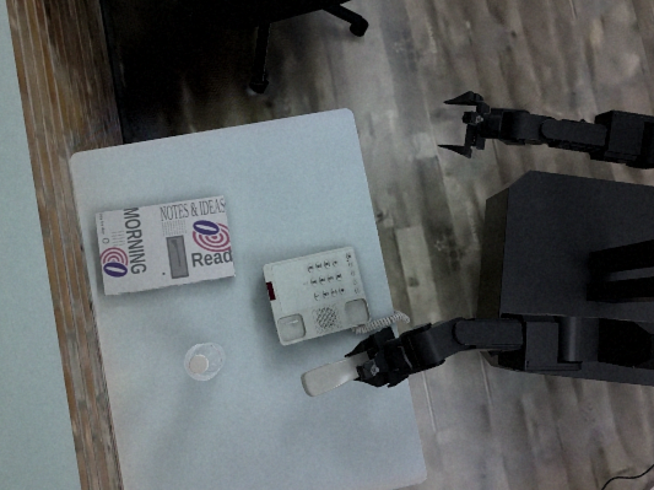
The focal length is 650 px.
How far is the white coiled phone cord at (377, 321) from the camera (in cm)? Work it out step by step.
Physical size ≈ 11.9 cm
Edges: (351, 328), (406, 315)
Size in pixels = sqrt((406 - 351)^2 + (328 - 315)^2) = 57 px
Distance = focal length * physical size / size in pixels = 650 * 11.9 / 57 = 135.7 cm
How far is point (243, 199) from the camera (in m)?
1.384
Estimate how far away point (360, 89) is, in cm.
222.4
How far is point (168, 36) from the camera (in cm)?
218.5
